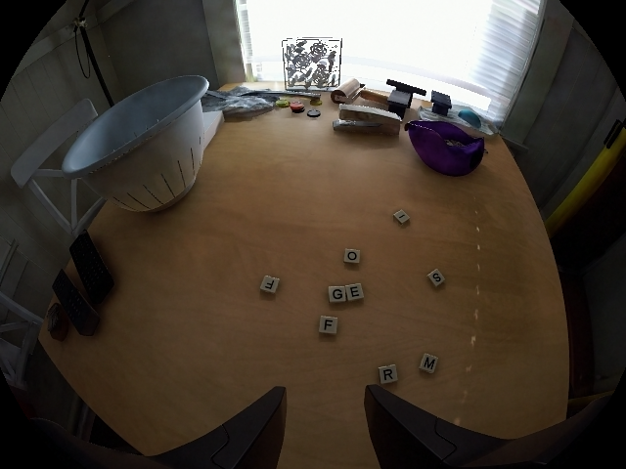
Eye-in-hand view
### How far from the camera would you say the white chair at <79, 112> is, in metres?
0.445 metres

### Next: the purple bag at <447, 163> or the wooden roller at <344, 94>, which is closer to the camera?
the purple bag

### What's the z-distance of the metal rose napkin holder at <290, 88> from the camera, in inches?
22.9 inches

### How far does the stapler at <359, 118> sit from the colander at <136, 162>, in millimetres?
387 millimetres

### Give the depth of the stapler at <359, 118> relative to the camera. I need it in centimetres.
41.4 centimetres

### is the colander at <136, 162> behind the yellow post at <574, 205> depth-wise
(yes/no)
no

